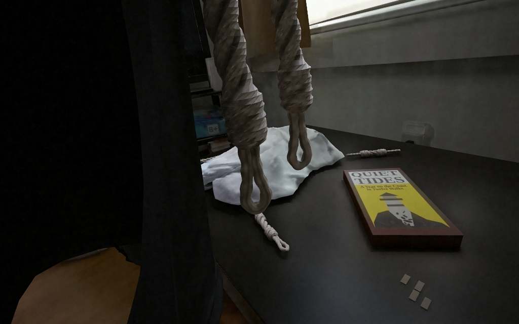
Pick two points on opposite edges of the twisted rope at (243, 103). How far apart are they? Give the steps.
Real span ≈ 1.5 cm
Opposite edges: (221, 108), (263, 100)
Apparent span = √((263 - 221)² + (108 - 100)²) = 43 px
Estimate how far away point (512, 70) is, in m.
0.687
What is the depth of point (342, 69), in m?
1.084
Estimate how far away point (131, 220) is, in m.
0.102
